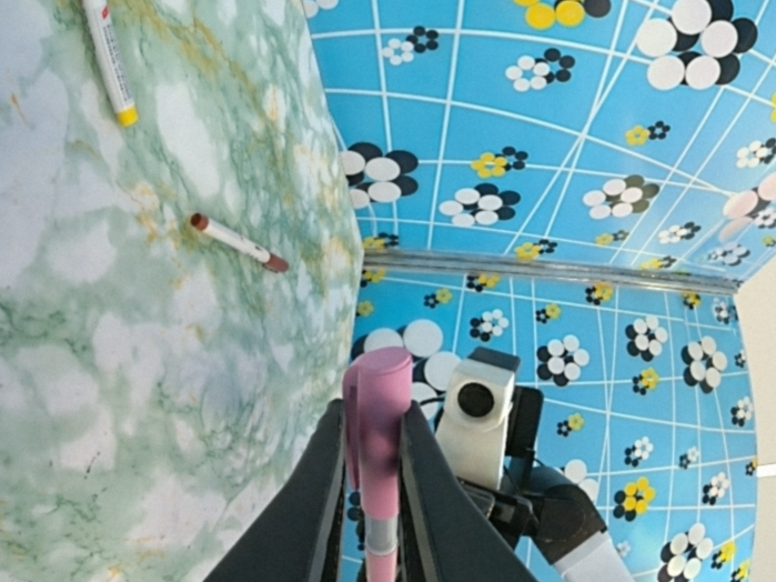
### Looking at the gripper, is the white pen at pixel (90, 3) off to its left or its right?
left

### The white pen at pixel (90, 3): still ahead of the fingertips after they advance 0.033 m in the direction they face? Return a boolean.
true

